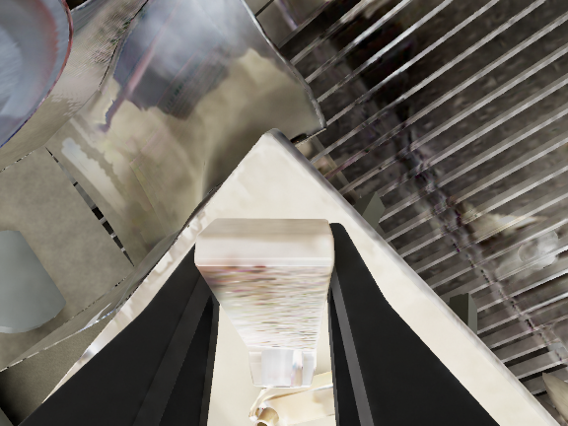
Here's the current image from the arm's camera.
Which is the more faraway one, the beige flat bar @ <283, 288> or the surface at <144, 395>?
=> The beige flat bar @ <283, 288>
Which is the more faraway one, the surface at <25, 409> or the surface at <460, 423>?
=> The surface at <25, 409>
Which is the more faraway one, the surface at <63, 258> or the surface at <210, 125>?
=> The surface at <63, 258>
